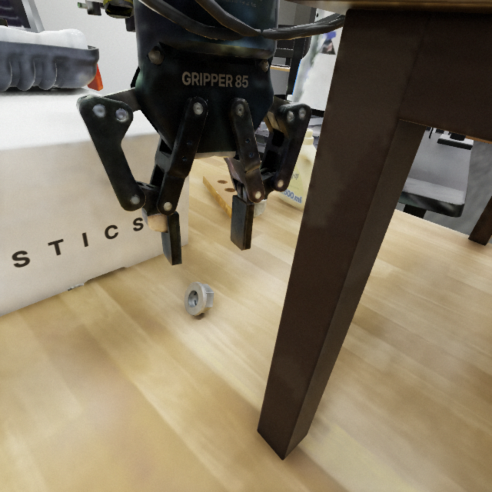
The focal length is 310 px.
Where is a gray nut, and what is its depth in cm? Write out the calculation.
Location: (194, 297)
Opposite edges: (199, 282), (199, 314)
Size in pixels = 314 - 282 = 32 px
Physical size ≈ 2.3 cm
Distance from the camera = focal length × physical size / size in pixels = 310 × 2.3 / 32 = 22.3 cm
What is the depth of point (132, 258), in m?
0.27
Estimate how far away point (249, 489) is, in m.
0.14
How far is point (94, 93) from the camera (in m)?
0.35
